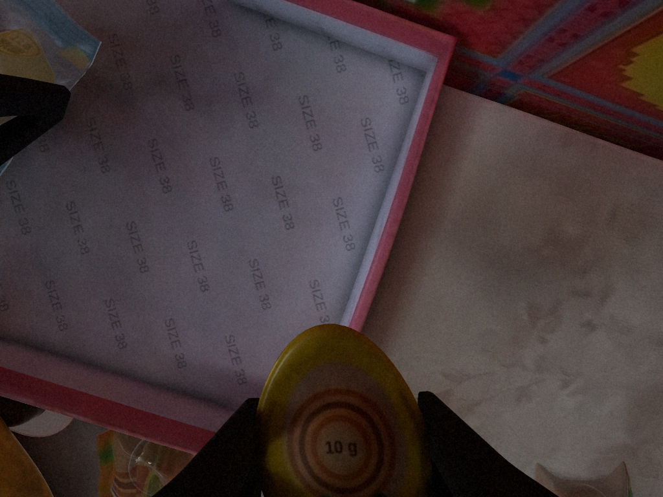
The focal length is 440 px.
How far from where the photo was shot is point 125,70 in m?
0.182

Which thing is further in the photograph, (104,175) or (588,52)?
(104,175)

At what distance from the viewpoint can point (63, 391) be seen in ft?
0.567

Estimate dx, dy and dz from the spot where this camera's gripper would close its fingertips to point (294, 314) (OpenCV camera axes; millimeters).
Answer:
(-18, -11, 87)

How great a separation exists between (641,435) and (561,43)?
6.68 inches

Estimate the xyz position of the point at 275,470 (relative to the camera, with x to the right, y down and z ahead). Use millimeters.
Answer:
(-12, 48, 95)

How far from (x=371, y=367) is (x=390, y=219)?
0.273 ft

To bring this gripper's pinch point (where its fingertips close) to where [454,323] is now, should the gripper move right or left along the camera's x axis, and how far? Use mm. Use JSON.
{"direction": "right", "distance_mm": 53}

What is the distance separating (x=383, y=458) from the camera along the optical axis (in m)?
0.092

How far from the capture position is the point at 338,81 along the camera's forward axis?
0.183m

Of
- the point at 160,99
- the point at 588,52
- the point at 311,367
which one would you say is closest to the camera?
the point at 311,367

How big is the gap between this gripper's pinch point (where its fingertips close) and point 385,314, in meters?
0.092

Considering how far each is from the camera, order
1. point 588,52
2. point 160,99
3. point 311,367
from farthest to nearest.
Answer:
point 160,99
point 588,52
point 311,367

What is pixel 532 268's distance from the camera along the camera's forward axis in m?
0.191

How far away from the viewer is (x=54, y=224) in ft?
0.617

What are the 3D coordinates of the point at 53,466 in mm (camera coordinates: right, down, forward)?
(-127, 100, 200)

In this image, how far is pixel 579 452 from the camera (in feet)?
0.628

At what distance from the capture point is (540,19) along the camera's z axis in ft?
0.429

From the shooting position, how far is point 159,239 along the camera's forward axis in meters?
0.188

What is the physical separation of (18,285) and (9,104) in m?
0.092

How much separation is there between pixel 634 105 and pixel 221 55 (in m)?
0.162

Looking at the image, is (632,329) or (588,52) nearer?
(588,52)

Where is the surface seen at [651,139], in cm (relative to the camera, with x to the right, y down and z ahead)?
(14.0, -4.8, 19.1)

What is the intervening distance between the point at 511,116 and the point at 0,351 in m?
0.239

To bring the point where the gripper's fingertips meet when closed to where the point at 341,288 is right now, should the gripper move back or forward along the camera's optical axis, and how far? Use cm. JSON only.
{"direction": "forward", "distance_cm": 8.6}

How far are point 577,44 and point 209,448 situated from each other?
152 millimetres

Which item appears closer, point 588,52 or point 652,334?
point 588,52
